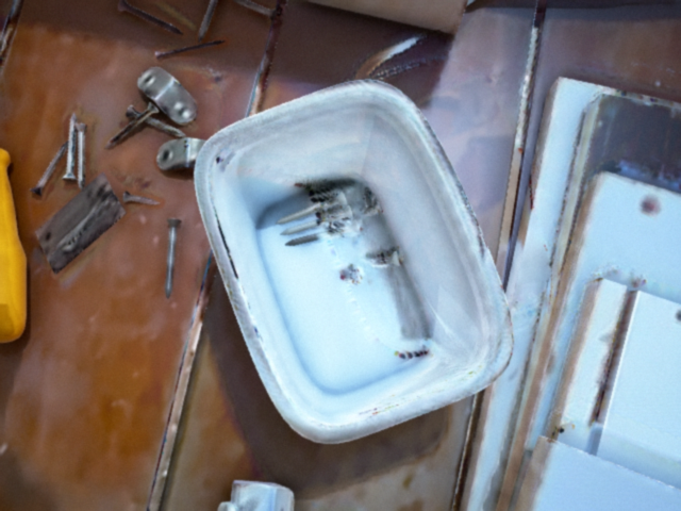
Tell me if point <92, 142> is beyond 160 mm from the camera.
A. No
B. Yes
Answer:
B. Yes
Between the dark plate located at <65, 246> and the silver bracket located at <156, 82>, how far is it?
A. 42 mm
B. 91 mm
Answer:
B. 91 mm
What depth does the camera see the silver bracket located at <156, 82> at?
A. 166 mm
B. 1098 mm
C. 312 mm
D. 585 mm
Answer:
C. 312 mm
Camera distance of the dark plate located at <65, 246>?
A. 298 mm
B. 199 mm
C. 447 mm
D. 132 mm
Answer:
A. 298 mm
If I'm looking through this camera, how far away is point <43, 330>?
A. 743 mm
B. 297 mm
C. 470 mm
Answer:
B. 297 mm
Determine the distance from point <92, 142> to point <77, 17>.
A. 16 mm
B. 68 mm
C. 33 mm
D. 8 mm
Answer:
B. 68 mm
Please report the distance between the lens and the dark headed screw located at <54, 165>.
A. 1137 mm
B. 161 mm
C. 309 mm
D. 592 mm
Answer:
C. 309 mm
